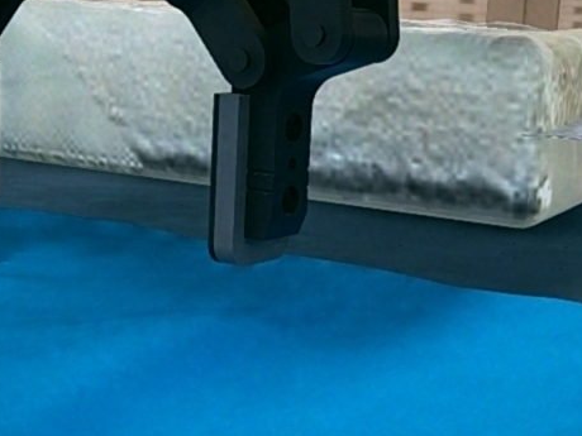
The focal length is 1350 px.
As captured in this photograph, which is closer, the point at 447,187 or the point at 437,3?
the point at 447,187

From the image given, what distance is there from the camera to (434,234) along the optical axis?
1.545ft

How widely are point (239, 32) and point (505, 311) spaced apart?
0.098 metres

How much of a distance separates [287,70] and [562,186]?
0.810ft

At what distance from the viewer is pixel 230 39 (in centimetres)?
28.4

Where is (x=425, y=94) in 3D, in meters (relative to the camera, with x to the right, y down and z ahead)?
(0.049, -0.045, 0.494)

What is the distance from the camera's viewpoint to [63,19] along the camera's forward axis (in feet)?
1.888

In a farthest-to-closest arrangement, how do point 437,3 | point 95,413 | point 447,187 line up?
point 437,3, point 447,187, point 95,413

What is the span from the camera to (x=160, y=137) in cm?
55.7

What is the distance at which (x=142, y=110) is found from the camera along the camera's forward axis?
560 millimetres

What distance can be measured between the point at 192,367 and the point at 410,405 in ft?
0.143

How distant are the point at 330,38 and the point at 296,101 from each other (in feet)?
0.080

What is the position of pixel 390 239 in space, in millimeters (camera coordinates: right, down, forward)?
(34, 7, 456)

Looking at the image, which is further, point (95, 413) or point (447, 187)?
point (447, 187)

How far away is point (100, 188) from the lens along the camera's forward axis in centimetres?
52.9

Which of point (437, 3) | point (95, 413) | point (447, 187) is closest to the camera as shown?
point (95, 413)

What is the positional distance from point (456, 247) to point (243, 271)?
115 millimetres

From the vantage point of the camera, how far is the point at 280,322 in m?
0.313

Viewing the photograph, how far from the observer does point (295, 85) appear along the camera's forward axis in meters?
0.286

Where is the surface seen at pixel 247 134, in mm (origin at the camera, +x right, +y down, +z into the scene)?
(-9, -18, 290)

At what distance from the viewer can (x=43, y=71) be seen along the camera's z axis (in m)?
0.584

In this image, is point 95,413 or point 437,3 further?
point 437,3

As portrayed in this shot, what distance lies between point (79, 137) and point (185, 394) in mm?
338
